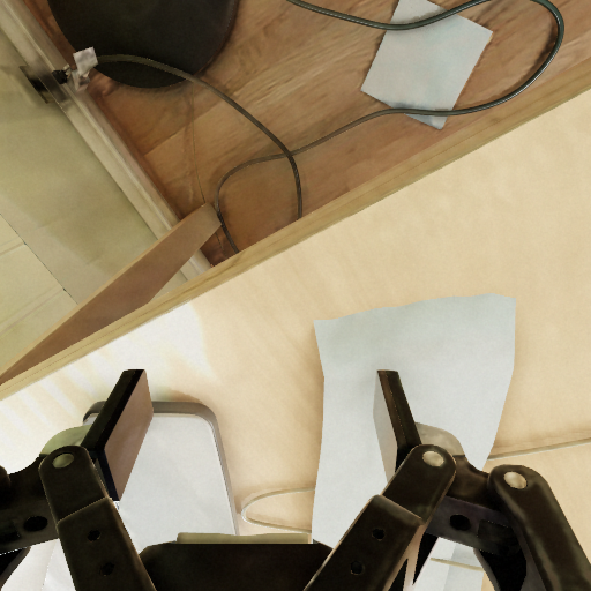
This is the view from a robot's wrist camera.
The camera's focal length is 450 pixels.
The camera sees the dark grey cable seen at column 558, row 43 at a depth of 73.1 centimeters.
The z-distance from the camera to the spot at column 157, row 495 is 23.2 centimeters.
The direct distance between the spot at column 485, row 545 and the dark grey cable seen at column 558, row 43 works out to 86.3 centimeters.
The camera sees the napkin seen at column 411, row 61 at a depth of 78.2 centimeters.
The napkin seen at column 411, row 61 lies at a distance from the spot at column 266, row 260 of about 75.3 centimeters.
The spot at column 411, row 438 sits 12.5 centimeters from the camera.
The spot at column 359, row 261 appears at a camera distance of 16.9 centimeters.
